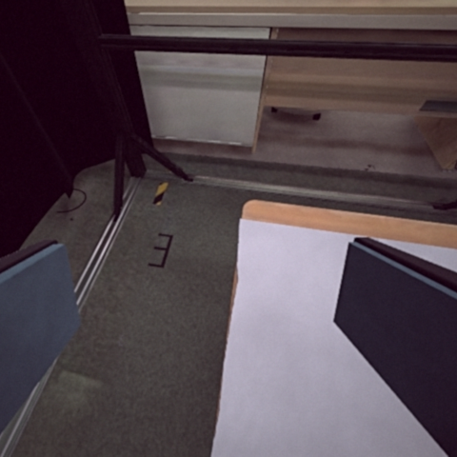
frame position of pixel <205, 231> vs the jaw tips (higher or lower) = higher
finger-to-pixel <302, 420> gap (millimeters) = 350
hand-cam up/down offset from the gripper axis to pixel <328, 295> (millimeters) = down by 182
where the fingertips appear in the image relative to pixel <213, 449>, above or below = above
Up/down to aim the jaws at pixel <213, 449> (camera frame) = down
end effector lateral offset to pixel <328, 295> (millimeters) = right by 221
